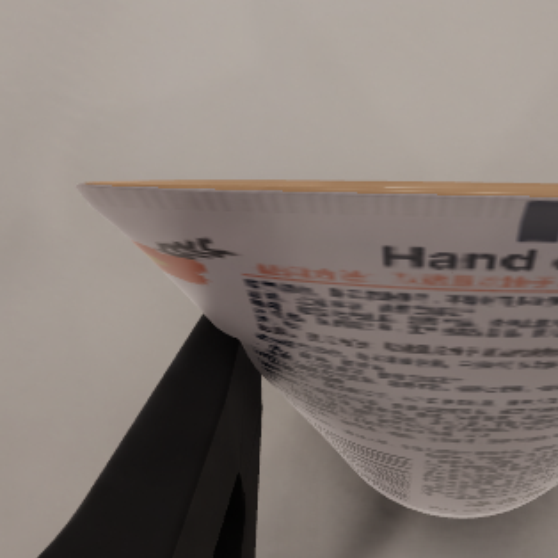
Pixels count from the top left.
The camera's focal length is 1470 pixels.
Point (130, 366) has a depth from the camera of 202 mm.
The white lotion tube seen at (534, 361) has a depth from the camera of 114 mm.
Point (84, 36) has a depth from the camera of 211 mm.
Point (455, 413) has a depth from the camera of 127 mm.
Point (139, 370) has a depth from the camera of 202 mm.
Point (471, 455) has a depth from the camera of 141 mm.
